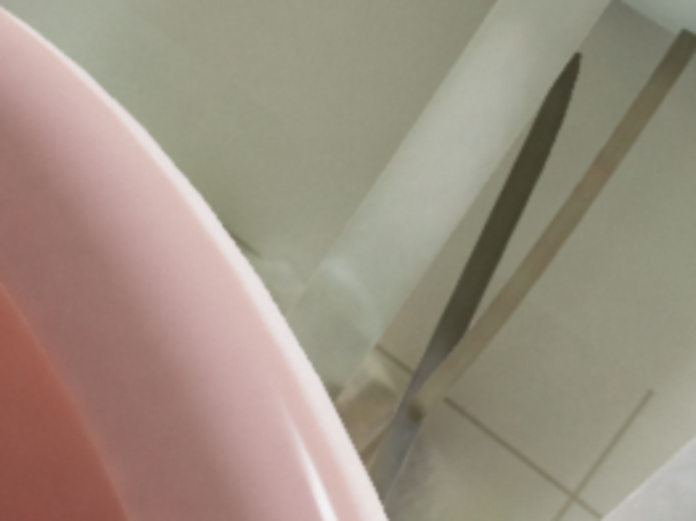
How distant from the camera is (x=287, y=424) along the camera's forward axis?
119 mm

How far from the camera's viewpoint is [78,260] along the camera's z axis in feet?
0.43

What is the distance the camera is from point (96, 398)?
12.7 centimetres

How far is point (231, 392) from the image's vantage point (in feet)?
0.39

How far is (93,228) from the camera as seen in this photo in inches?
5.17

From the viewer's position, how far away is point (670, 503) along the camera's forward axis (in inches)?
27.70

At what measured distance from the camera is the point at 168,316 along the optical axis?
0.409 feet
